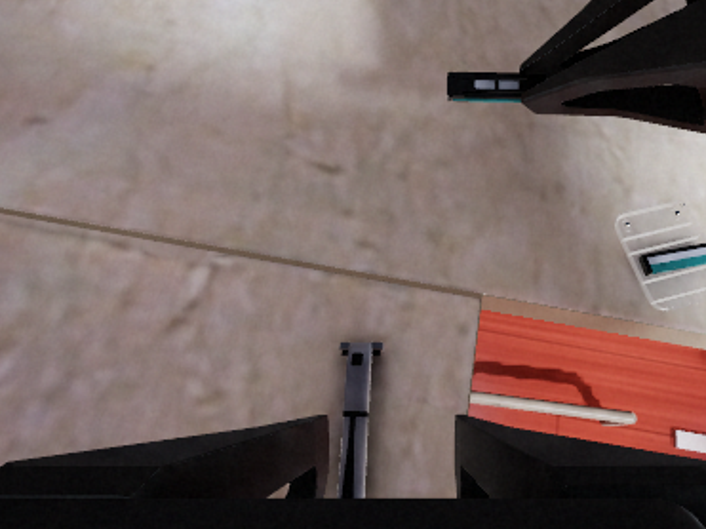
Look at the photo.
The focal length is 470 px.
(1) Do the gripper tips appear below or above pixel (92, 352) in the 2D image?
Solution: below
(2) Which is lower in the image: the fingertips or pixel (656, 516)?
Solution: pixel (656, 516)
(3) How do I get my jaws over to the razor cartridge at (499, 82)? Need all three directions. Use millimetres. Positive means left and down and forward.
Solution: -40, -108, +84
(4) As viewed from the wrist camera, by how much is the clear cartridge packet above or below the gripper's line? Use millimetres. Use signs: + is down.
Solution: -39
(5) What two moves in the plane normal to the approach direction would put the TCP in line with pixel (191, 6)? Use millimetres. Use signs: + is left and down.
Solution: +139, -186
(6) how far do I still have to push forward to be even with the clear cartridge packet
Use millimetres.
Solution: 138
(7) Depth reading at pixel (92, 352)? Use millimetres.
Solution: 219
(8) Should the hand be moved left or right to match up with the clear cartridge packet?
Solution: right
